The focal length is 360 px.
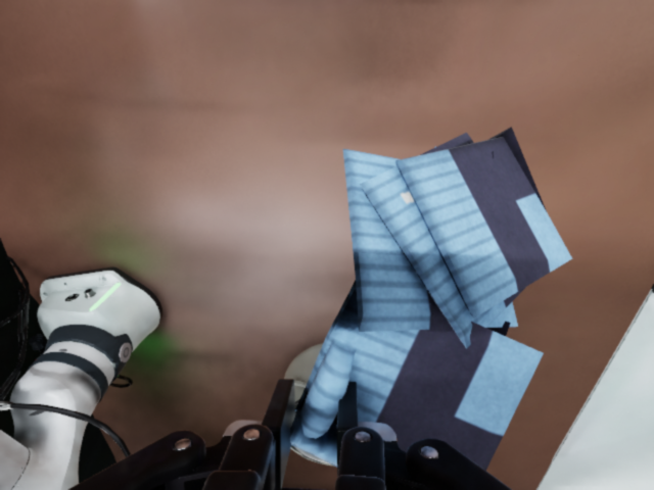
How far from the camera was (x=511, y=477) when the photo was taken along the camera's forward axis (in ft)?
3.328

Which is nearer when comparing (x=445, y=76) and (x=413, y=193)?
(x=413, y=193)

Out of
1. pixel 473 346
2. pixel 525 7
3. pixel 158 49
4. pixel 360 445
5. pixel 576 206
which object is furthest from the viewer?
pixel 576 206

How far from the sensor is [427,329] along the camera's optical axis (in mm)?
149

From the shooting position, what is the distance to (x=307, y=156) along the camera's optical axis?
57.4 cm

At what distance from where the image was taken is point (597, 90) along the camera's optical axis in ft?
1.683

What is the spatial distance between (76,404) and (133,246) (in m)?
0.270

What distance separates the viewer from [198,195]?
2.011 ft

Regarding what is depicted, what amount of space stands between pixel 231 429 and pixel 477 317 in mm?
105

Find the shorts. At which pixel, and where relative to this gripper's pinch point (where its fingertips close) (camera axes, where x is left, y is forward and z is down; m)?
(460, 228), offset (-0.063, 0.008, -0.075)

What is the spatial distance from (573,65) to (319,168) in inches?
15.02

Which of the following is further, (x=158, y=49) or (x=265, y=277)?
(x=265, y=277)

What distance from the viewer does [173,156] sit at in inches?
22.85

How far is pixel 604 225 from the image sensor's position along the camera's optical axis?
0.618 metres

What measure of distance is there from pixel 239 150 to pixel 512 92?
411 mm

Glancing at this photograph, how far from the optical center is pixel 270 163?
22.89 inches

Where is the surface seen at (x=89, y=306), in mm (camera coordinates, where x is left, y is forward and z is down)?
(410, 628, 107)

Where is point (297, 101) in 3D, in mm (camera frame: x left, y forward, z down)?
(43, 533, -211)
